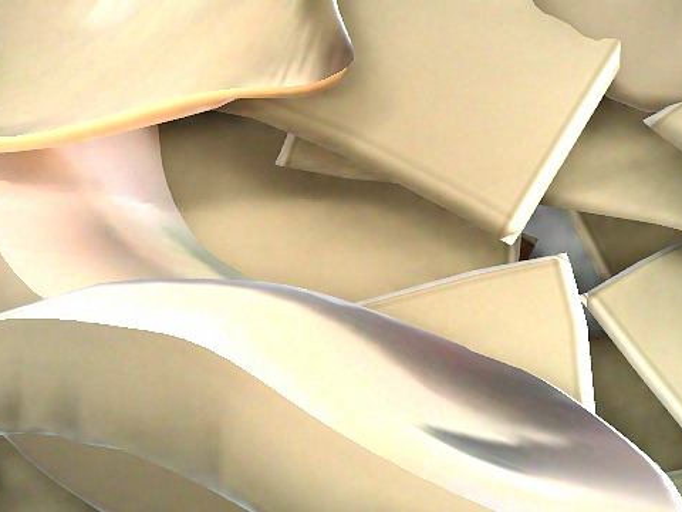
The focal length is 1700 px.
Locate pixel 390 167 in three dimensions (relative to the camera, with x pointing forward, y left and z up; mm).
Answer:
(924, -27, 48)

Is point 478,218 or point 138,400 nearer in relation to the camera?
point 138,400

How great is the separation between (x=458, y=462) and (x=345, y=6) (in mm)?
366

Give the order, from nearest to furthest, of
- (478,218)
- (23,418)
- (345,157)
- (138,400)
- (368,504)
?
(368,504) → (138,400) → (23,418) → (478,218) → (345,157)

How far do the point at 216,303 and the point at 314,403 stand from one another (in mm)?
102

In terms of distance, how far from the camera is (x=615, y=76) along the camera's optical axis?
906mm

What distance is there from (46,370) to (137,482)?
117 millimetres

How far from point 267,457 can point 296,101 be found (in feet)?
1.154

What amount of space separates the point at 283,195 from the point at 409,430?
297mm

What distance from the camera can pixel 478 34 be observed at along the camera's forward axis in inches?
36.88

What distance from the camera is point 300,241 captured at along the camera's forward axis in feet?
3.127

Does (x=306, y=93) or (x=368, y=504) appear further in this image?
(x=306, y=93)

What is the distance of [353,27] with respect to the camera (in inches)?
38.14

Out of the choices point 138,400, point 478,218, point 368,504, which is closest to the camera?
point 368,504

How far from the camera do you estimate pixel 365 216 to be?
0.971m

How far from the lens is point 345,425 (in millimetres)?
665

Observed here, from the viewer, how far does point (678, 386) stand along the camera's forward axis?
858mm

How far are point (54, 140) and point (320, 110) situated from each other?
153 millimetres

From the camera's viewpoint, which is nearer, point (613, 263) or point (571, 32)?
point (571, 32)

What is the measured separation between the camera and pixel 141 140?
102.0 centimetres

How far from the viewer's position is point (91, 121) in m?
0.891

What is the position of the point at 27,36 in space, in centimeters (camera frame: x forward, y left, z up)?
(97.9, 18.0, 12.6)

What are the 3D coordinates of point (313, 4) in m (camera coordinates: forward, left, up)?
(0.942, 0.015, 0.139)
